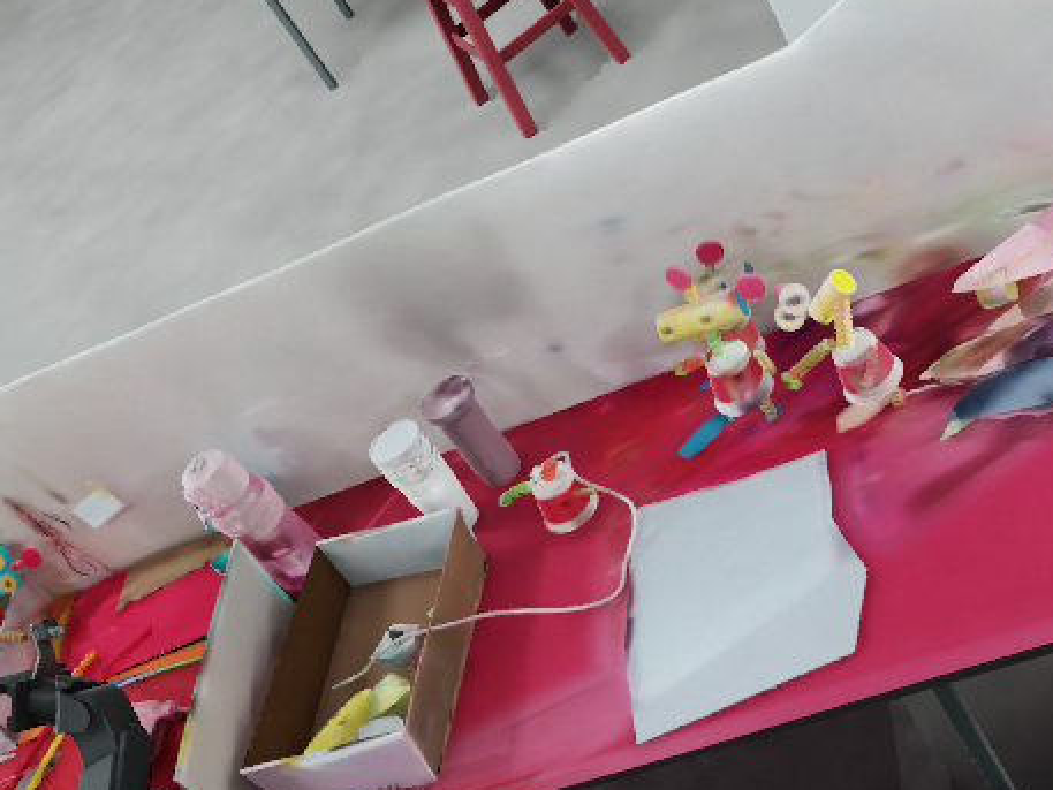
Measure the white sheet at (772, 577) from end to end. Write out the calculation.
Actual size: about 29.5 cm
Edge pixels: (626, 630), (852, 549)
Apparent size = sqrt((852 - 626)^2 + (630 - 549)^2) = 240 px
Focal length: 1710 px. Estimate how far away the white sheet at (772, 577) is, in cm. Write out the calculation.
Depth = focal length * actual size / apparent size = 1710 * 29.5 / 240 = 210.2 cm
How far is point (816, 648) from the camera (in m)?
1.93
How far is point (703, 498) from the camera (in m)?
2.17
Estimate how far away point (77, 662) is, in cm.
254.1
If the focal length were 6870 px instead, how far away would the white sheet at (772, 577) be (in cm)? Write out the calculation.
Depth = focal length * actual size / apparent size = 6870 * 29.5 / 240 = 844.4 cm
